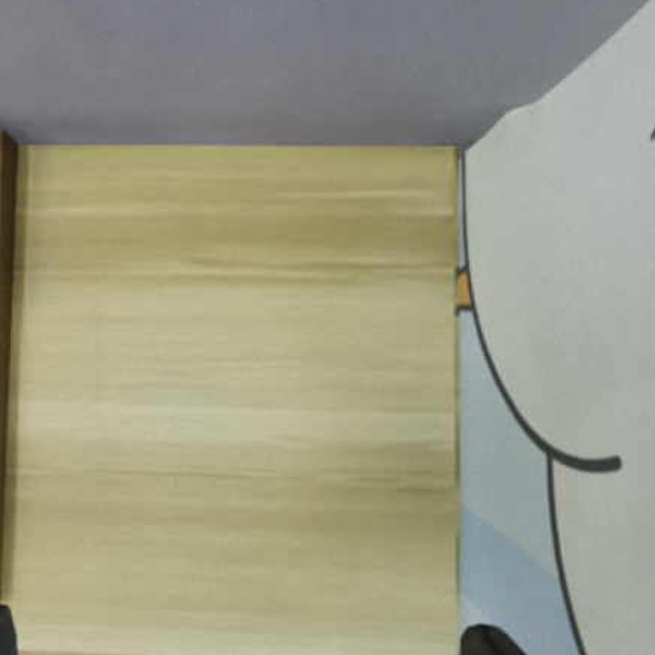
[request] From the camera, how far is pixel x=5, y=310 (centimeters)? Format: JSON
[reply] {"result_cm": 36.3}
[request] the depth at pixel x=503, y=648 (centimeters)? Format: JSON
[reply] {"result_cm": 8.9}
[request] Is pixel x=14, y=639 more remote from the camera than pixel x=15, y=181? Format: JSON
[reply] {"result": false}
